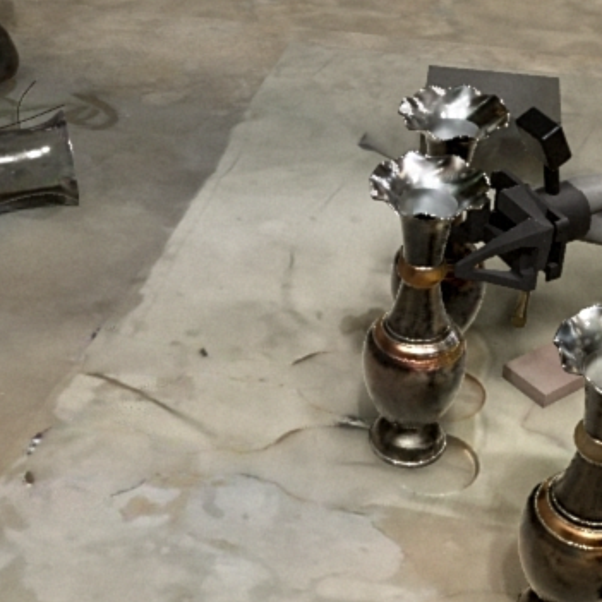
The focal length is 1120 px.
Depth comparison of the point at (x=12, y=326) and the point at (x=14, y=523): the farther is the point at (x=12, y=326).
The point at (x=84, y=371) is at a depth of 4.0 feet.
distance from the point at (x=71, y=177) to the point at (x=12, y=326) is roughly 0.8 feet
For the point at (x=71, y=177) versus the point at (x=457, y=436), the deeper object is the point at (x=71, y=177).
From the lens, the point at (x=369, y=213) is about 4.8 feet away.
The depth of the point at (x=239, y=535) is 3.4 feet.
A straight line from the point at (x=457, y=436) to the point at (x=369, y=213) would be 1.4 feet long.
